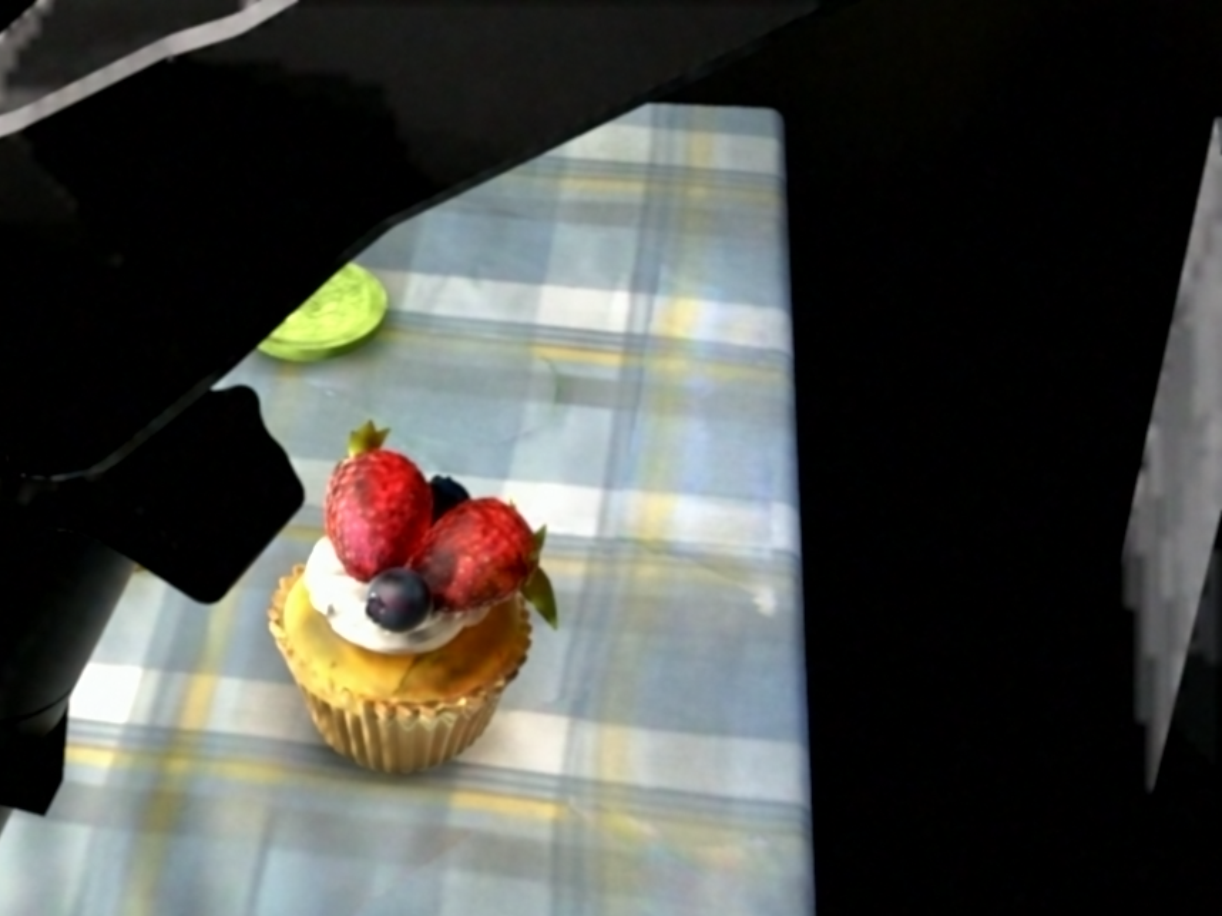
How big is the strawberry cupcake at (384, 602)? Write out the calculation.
True size ≈ 5.7 cm
Endpoints: (310, 560), (516, 677)
Size in the image = √((516 − 310)² + (677 − 560)²) = 237 px
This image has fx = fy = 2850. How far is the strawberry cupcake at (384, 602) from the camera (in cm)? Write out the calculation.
Distance from the camera = focal length × true size ÷ size in the image = 2850 × 5.7 ÷ 237 = 68.5 cm
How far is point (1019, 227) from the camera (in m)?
1.393
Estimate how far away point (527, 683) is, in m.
0.729
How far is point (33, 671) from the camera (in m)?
0.477
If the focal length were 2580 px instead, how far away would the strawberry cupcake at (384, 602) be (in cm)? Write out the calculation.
Distance from the camera = focal length × true size ÷ size in the image = 2580 × 5.7 ÷ 237 = 62.1 cm
